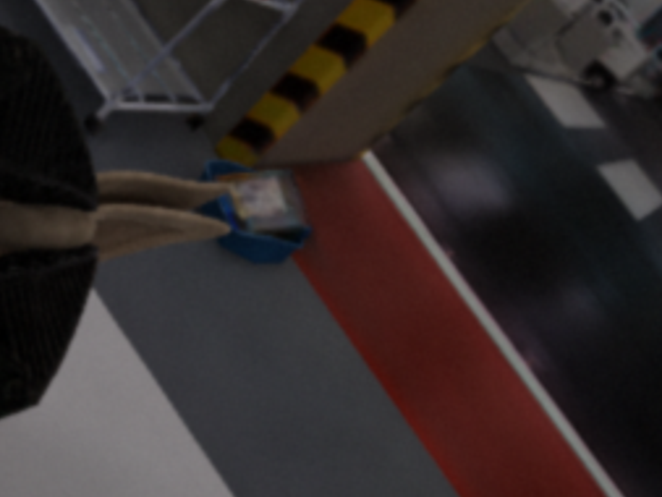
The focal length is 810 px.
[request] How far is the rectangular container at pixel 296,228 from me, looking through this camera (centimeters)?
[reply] Roughly 215 centimeters.
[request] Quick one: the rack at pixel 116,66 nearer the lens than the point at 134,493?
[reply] Nope
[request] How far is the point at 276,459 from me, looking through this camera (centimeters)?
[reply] It's roughly 173 centimeters from the lens.
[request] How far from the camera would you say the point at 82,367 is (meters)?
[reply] Approximately 0.47 meters.
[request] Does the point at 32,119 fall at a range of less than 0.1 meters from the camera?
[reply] Nope
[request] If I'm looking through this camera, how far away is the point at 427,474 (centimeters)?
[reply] Close to 208 centimeters.
